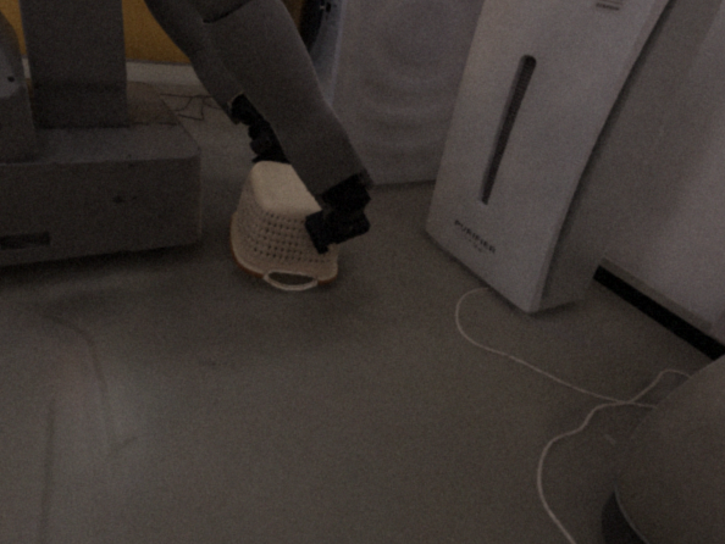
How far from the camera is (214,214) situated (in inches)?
49.93

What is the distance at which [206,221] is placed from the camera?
4.042 ft

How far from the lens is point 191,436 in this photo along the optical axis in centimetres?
72.5

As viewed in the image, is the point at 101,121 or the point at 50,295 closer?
the point at 50,295

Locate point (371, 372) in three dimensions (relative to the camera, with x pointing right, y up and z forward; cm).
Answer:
(1.6, -17.4, 89.6)

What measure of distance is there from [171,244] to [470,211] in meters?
0.65

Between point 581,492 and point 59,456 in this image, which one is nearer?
point 59,456

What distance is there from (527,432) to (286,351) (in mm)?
422

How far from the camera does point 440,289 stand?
3.795 ft

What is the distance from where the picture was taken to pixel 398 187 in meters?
1.61

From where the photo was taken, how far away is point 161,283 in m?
1.00

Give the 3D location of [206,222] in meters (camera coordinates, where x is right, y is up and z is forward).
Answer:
(-0.374, 0.119, 1.227)

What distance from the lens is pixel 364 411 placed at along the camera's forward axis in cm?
81.9

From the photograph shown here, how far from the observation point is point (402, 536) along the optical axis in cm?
65.8

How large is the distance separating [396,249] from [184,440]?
28.04 inches

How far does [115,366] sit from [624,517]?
0.74 m

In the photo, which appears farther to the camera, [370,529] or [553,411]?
[553,411]
